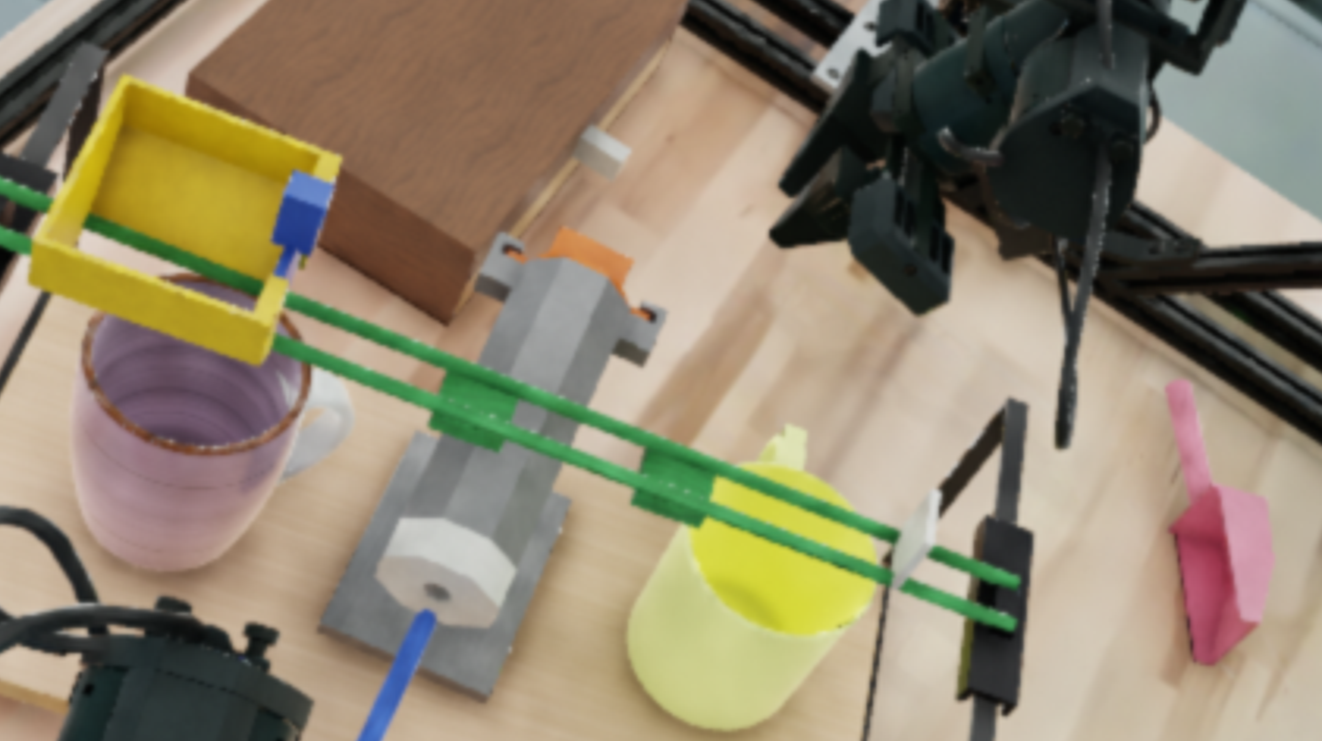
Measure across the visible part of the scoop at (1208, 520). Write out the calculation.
Real span ≈ 5.6 cm
Endpoints: (1168, 525), (1268, 513)
Span in pixels = √((1268 - 1168)² + (525 - 513)²) = 101 px
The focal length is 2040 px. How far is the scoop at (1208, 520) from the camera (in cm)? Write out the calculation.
Distance = focal length × real span / span in pixels = 2040 × 5.6 / 101 = 113.1 cm
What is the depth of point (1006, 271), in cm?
118.3
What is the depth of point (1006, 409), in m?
0.871
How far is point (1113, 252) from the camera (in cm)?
117.1
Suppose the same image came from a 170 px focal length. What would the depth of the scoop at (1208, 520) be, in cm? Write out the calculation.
Distance = focal length × real span / span in pixels = 170 × 5.6 / 101 = 9.4 cm
